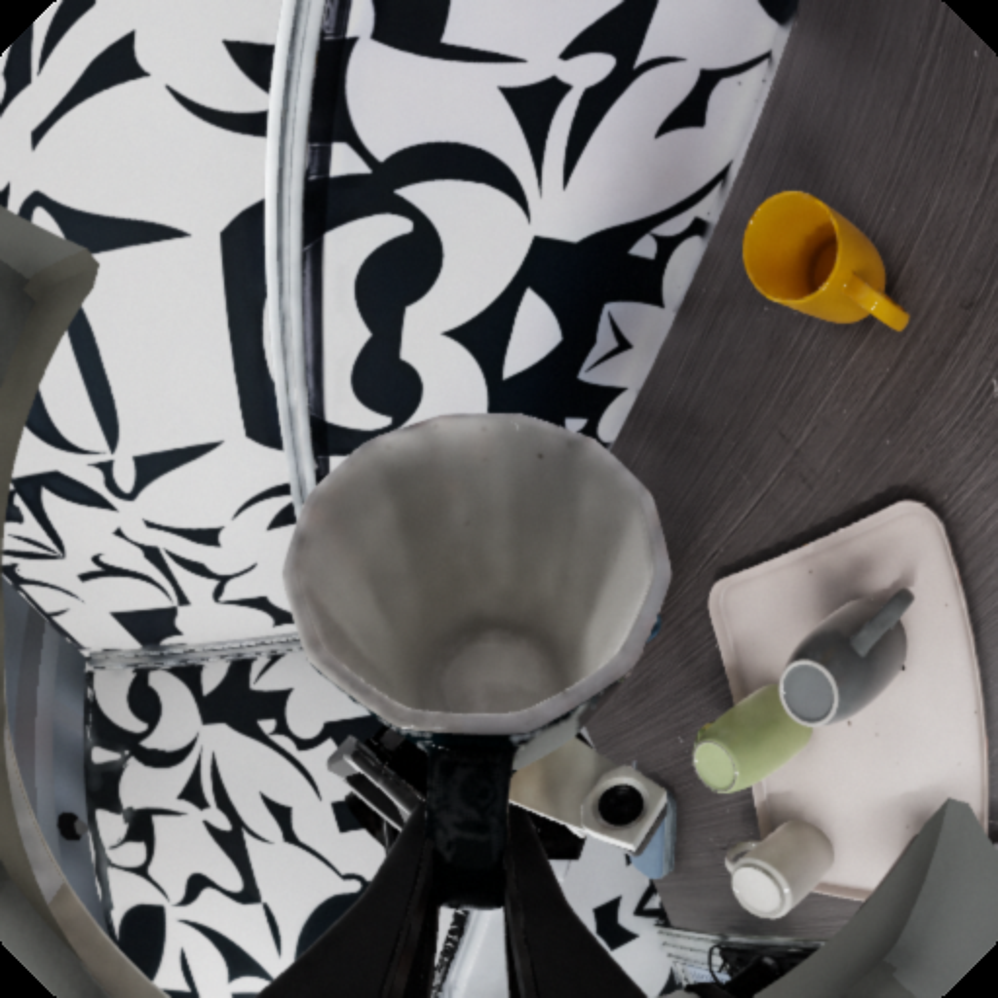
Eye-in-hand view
The gripper's remaining advance to be level with the yellow mug located at (839, 262) is 16.8 centimetres.
Ignoring sideways offset, the grey mug located at (817, 683) is ahead of the fingertips along the approach axis by 13.3 centimetres.
The white mug located at (770, 868) sits 41.9 centimetres from the gripper's fingertips.
To point straight at the yellow mug located at (839, 262), the robot's hand shifts in its camera picture up.
With respect to the gripper tips, the lateral displacement of the yellow mug located at (839, 262) is 21.1 centimetres to the right.
To grasp the light green mug located at (739, 733), the jaws have to slide right.
